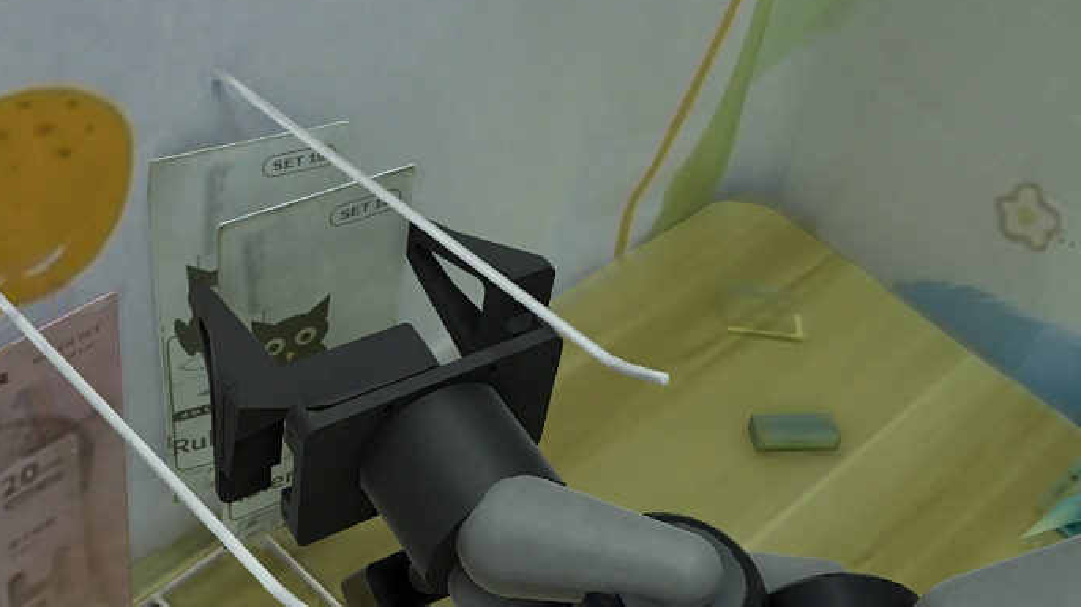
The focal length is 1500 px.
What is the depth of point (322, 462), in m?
0.495
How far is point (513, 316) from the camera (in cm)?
55.3
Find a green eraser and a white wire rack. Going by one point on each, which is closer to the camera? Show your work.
Green eraser: at (818, 434), depth ≈ 82.8 cm
White wire rack: at (256, 568), depth ≈ 41.0 cm
Compare the depths: 41.0 < 82.8
Closer to the camera: white wire rack
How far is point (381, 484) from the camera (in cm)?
49.9
